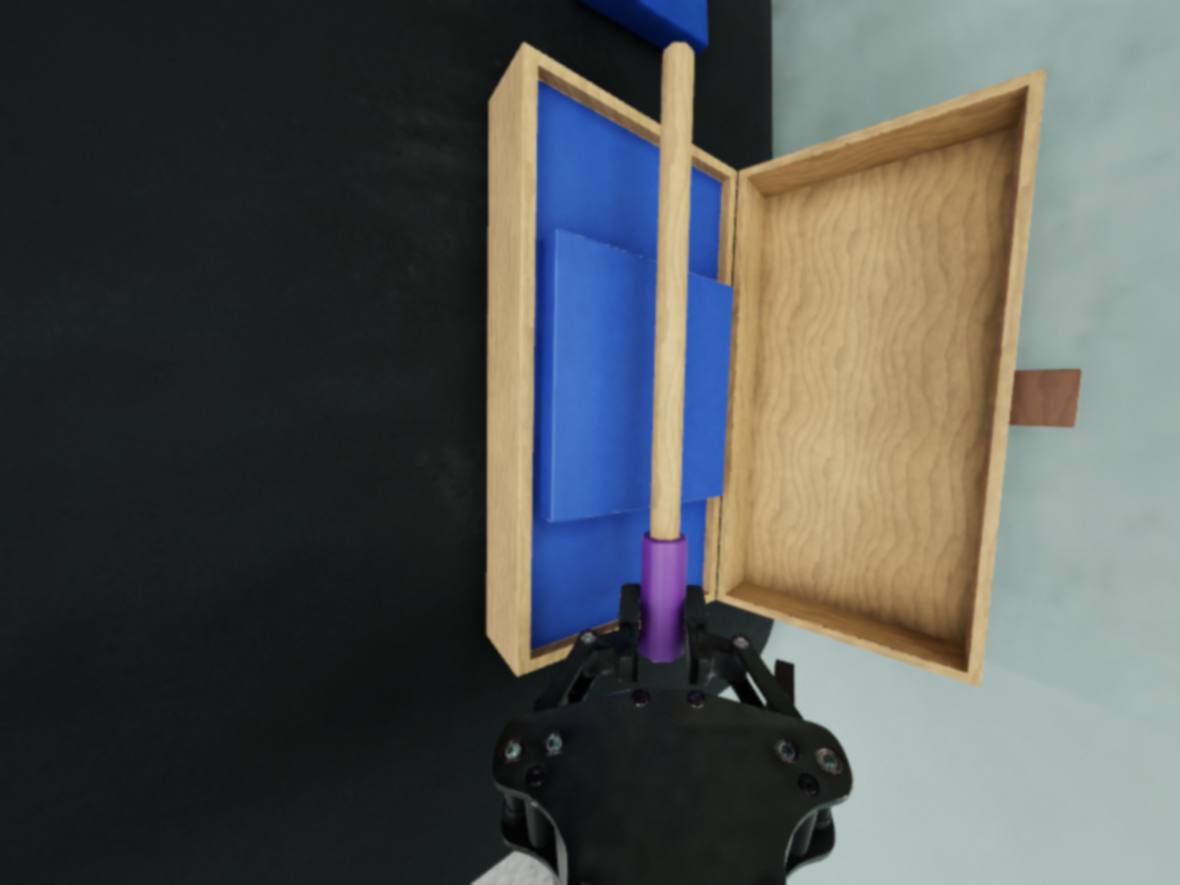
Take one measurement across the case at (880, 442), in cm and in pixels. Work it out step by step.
Actual size ≈ 26.2 cm
Opposite edges: (874, 652), (890, 120)
Apparent size = √((890 - 874)² + (652 - 120)²) = 532 px
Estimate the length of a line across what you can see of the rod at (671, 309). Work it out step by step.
Actual size ≈ 22.9 cm
Opposite edges: (660, 662), (681, 43)
Apparent size = √((681 - 660)² + (662 - 43)²) = 619 px
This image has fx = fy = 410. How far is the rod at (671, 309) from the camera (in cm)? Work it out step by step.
Depth = focal length · actual size / apparent size = 410 · 22.9 / 619 = 15.2 cm
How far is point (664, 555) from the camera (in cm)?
15.6
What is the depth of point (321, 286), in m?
0.16
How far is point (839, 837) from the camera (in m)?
0.38
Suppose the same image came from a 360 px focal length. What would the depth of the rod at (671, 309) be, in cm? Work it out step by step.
Depth = focal length · actual size / apparent size = 360 · 22.9 / 619 = 13.3 cm
